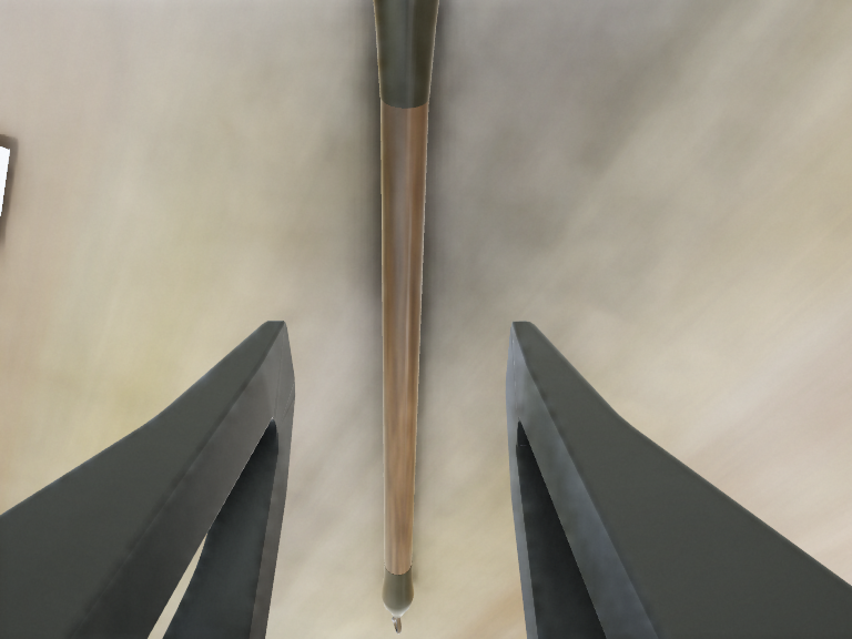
The picture puts the brush @ (406, 85) at a depth of 11.8 cm.
Seen from the camera, the point at (354, 9) lies at a depth of 12.0 cm.
The distance separating the point at (34, 53) from the fingertips is 7.7 cm.
Distance from the claw tips to the point at (216, 121) is estimated at 5.4 cm.
The lateral shift required before the jaws line up with the brush @ (406, 85) is 0.1 cm to the right.
The arm's lateral step to align the jaws with the point at (354, 9) is 0.7 cm to the left.
